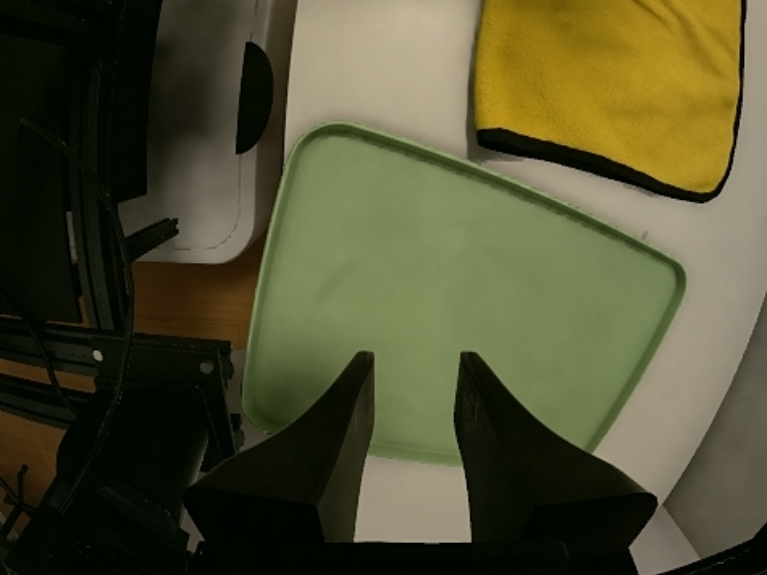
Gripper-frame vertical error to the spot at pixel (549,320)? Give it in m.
0.077m down
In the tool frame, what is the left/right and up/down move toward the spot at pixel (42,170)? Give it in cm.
28.9cm to the left, 8.3cm up
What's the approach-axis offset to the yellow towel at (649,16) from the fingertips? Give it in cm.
19.7cm
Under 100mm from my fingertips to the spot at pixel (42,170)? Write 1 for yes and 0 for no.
0
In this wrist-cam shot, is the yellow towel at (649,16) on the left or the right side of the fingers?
Right
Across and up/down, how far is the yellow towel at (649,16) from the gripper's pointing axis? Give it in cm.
19.3cm to the right, 19.4cm up
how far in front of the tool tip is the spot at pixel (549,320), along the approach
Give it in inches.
7.3in
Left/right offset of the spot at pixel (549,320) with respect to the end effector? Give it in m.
0.115m to the right
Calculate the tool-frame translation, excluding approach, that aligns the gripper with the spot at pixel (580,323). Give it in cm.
14.7cm to the right, 8.3cm down
